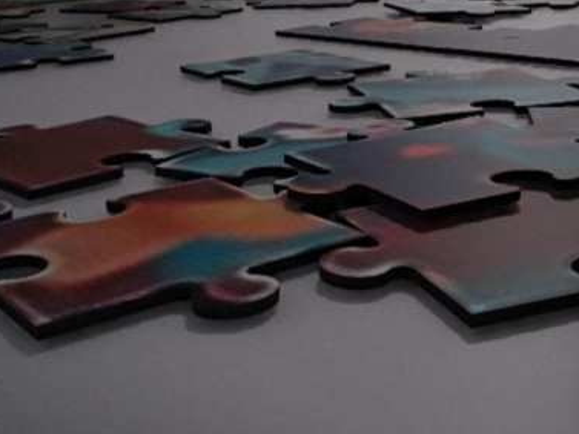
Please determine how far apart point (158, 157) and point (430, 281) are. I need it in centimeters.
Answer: 8.4 centimeters.
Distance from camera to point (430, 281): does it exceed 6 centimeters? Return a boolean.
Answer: True
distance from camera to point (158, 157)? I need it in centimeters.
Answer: 19.0 centimeters.
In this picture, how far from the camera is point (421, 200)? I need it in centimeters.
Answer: 14.5 centimeters.
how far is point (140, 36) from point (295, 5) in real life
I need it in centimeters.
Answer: 9.1 centimeters.
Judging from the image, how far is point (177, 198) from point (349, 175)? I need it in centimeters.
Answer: 2.8 centimeters.
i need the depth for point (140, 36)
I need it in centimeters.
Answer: 39.5 centimeters.
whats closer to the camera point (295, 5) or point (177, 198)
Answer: Point (177, 198).
